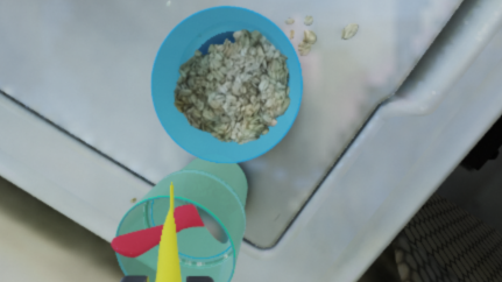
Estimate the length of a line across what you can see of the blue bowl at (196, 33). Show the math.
Actual size: about 12.0 cm
Edge pixels: (227, 6), (227, 162)
Size in the image = 162 - 6 = 156 px
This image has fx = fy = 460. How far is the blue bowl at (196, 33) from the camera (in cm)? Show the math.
Distance from the camera = focal length * actual size / size in the image = 460 * 12.0 / 156 = 35.4 cm
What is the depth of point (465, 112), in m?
0.367
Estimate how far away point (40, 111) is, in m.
0.457
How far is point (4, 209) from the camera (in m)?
0.550
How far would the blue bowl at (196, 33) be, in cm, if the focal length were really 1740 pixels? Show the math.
Distance from the camera = focal length * actual size / size in the image = 1740 * 12.0 / 156 = 133.8 cm
